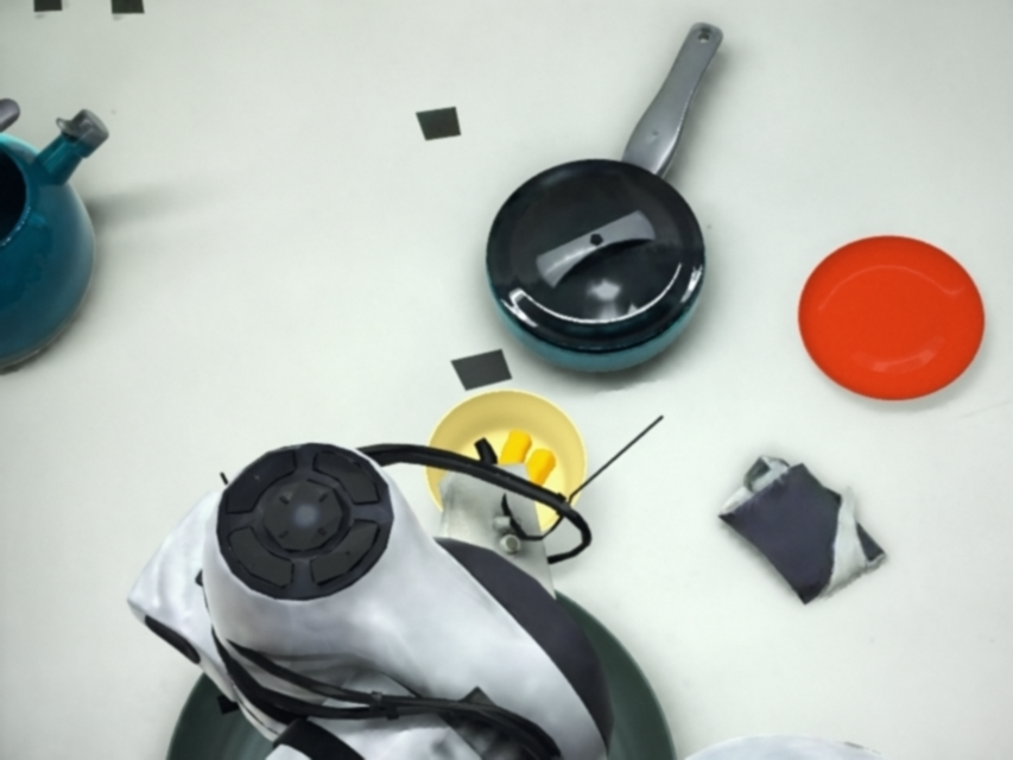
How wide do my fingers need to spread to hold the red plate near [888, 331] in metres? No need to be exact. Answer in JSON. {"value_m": 0.1}
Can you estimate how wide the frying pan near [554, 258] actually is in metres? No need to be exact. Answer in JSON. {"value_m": 0.1}
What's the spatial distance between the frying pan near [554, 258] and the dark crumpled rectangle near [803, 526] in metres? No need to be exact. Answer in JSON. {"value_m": 0.2}
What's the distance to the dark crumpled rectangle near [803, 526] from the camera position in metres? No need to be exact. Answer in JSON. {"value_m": 1.9}
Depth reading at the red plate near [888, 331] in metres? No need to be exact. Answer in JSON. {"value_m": 1.9}
